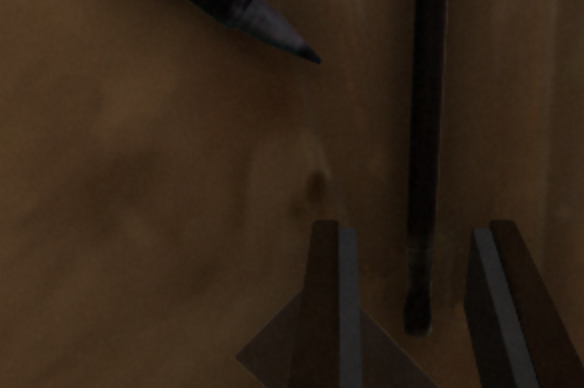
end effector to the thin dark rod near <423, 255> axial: 0.3 in.
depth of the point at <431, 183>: 5.5 in.
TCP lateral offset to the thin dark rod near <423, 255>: 0.1 in right.
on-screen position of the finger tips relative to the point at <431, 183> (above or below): Below.
